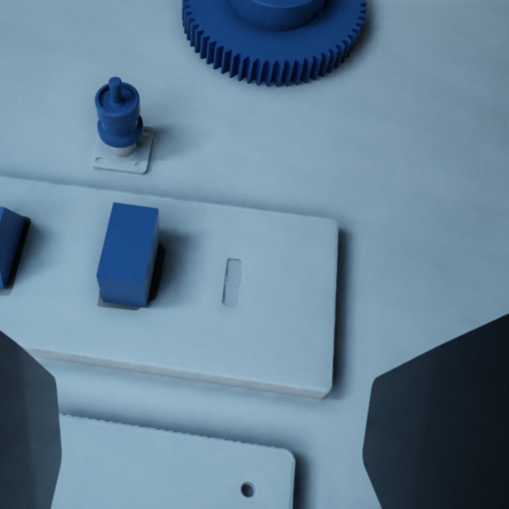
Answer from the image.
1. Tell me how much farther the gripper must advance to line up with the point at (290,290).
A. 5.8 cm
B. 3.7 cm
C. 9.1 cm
C
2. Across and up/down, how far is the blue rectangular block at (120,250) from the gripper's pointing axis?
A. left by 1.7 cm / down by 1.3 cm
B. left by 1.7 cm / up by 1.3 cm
A
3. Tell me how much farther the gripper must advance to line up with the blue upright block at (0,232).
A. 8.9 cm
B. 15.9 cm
A
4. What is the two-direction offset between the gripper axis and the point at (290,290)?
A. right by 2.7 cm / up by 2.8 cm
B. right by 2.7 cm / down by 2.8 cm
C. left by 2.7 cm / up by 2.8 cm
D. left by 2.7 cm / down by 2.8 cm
B
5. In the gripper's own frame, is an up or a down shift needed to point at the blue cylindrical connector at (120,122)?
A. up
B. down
A
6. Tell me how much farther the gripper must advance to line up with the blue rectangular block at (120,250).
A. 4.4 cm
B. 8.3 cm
B
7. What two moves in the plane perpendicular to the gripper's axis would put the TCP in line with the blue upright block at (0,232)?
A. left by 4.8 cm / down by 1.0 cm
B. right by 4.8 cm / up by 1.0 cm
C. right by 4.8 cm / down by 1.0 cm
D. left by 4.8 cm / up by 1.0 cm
A
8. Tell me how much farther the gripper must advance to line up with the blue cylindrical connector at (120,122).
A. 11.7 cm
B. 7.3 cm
A
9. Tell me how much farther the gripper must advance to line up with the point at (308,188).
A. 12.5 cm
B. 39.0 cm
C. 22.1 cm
A
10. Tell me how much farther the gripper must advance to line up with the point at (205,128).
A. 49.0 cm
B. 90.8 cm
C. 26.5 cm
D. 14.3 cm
D
